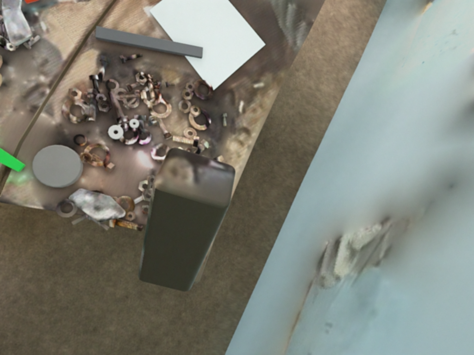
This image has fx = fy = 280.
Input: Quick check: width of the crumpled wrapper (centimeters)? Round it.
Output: Approx. 4cm.
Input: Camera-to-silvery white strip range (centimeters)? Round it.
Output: Approx. 41cm.
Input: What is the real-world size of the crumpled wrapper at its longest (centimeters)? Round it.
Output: Approx. 7cm.
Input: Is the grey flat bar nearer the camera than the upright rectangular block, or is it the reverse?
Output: The upright rectangular block.
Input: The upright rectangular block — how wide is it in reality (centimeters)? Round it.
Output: Approx. 9cm.
